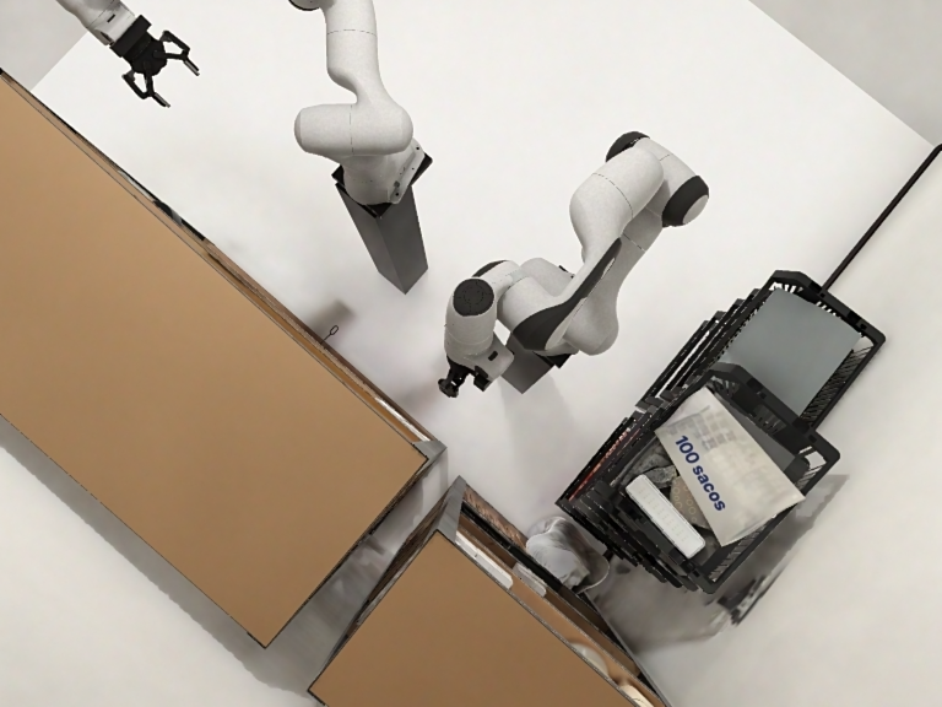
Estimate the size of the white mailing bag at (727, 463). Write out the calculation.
Actual size ≈ 31.4 cm
Endpoints: (686, 398), (764, 522)
Size in the image = √((764 - 686)² + (522 - 398)²) = 146 px
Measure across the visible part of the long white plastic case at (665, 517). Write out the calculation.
Actual size ≈ 19.9 cm
Endpoints: (632, 481), (697, 552)
Size in the image = √((697 - 632)² + (552 - 481)²) = 96 px
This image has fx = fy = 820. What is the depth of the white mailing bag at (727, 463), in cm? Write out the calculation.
Depth = focal length × actual size / size in the image = 820 × 31.4 / 146 = 176.4 cm
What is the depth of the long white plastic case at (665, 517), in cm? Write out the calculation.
Depth = focal length × actual size / size in the image = 820 × 19.9 / 96 = 170.0 cm
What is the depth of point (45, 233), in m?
1.328
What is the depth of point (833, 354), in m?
2.170
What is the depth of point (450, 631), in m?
1.263
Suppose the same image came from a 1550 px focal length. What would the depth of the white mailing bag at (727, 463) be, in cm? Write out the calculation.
Depth = focal length × actual size / size in the image = 1550 × 31.4 / 146 = 333.4 cm
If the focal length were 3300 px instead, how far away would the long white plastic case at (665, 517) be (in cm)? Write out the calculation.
Depth = focal length × actual size / size in the image = 3300 × 19.9 / 96 = 684.1 cm
